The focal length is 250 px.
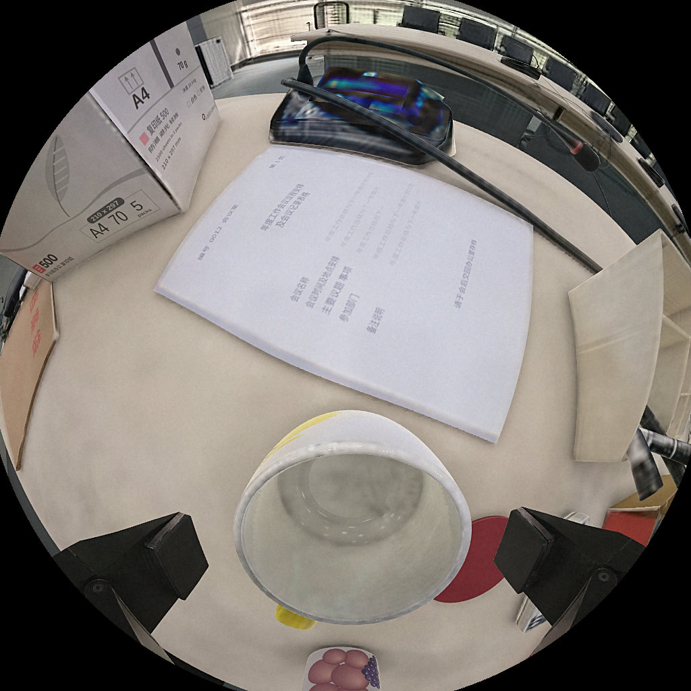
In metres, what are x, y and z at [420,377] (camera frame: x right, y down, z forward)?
(0.049, 0.021, 0.157)

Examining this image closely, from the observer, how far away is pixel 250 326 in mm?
164

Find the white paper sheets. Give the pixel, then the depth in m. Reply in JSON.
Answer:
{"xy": [449, 338], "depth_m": 0.162}

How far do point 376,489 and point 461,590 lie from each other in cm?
13.3

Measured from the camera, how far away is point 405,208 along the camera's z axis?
0.183m

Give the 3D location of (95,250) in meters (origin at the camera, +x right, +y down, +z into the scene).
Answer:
(-0.316, -0.121, 0.184)

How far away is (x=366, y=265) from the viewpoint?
175mm

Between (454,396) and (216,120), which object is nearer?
(454,396)

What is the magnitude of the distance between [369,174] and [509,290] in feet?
0.529

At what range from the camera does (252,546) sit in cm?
6.8

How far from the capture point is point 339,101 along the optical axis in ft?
0.555

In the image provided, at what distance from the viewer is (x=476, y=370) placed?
157 mm

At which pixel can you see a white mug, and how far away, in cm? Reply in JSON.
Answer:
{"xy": [382, 542], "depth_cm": 11.8}

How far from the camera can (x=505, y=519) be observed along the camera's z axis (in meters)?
0.130

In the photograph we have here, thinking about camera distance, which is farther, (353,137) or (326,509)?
(353,137)

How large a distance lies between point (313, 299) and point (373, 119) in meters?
0.197

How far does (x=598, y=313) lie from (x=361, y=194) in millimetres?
232

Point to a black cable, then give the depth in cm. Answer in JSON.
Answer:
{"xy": [454, 165], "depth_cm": 17.6}

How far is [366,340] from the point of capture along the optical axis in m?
0.162

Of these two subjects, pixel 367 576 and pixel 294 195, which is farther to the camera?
pixel 294 195
